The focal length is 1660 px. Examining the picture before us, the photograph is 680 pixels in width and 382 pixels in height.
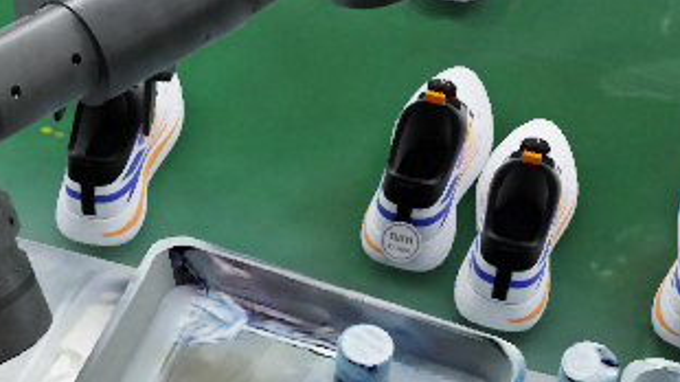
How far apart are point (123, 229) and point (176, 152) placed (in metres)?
0.148

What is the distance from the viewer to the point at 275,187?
1.681 m

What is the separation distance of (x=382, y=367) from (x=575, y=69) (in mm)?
576

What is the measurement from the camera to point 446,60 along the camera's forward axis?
6.032 ft

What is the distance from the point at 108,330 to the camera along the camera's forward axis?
142.3cm

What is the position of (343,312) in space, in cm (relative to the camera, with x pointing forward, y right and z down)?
(148.0, 0.3, 10.9)

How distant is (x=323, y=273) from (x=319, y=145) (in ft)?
0.583

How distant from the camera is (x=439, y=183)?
60.73 inches

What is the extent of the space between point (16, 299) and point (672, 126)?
1.045 metres

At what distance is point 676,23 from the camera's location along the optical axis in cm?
191.1

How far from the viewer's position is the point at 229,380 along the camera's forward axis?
1444mm

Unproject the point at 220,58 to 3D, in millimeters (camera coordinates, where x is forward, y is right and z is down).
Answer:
(1816, -131, -145)

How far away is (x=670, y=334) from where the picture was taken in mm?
1547

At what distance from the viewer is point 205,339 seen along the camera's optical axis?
4.841ft

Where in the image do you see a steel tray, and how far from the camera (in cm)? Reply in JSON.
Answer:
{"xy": [244, 374], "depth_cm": 145.1}
